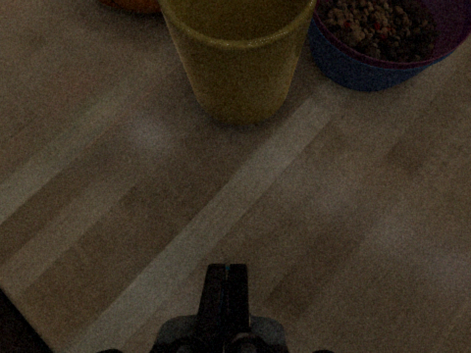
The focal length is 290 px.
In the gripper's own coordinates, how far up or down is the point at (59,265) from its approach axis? 5 cm down.
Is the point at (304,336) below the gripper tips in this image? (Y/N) Y.
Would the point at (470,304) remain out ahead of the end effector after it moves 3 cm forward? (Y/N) Y.
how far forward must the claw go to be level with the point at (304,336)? 5 cm.
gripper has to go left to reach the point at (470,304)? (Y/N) N.
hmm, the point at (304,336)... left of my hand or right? Right.
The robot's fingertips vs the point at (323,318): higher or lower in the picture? Higher.
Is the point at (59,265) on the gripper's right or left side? Left.
